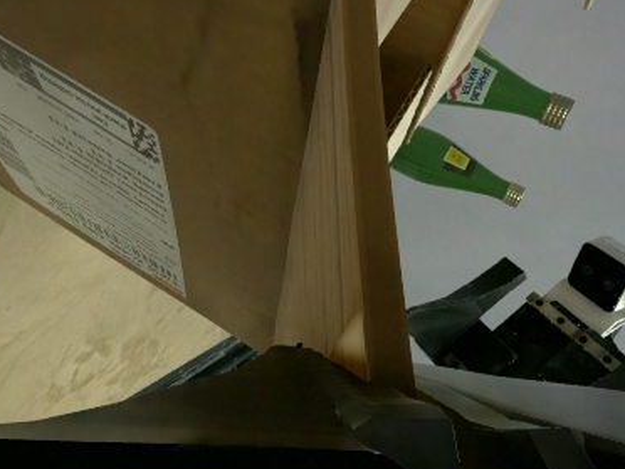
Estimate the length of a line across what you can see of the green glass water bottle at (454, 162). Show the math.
Actual size: about 5.4 cm
Edge pixels: (442, 188), (462, 148)
Size in pixels = sqrt((462 - 442)^2 + (188 - 148)^2) = 45 px
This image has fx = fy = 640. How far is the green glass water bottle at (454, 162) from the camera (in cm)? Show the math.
Depth = focal length * actual size / size in pixels = 640 * 5.4 / 45 = 76.8 cm
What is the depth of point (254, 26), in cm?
6.9
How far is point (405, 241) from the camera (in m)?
0.96
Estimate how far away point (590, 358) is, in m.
0.45
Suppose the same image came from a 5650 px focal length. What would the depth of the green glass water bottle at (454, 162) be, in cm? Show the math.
Depth = focal length * actual size / size in pixels = 5650 * 5.4 / 45 = 678.0 cm
